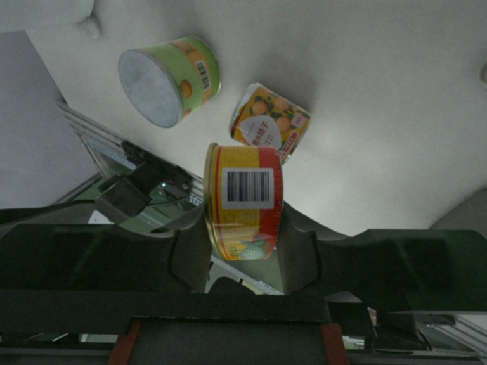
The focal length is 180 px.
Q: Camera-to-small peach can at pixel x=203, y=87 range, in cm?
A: 20.5 cm
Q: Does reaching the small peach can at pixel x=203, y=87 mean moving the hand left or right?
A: left
